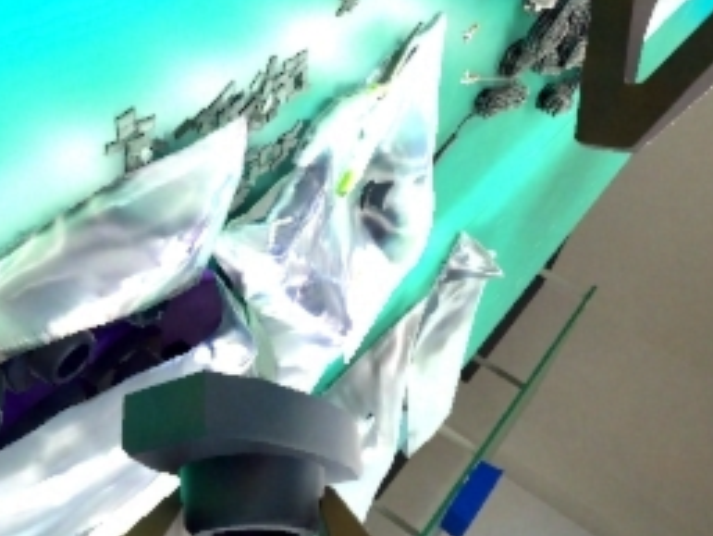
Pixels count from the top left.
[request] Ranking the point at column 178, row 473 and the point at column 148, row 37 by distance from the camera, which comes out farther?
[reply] point at column 148, row 37
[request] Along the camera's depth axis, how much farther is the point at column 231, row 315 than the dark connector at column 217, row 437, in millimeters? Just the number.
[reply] 249
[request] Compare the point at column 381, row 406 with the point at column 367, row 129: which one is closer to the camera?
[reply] point at column 367, row 129
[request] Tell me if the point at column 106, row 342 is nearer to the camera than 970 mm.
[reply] Yes.
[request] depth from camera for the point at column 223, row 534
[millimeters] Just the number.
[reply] 147
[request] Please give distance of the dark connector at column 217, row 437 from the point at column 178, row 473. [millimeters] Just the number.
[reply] 24
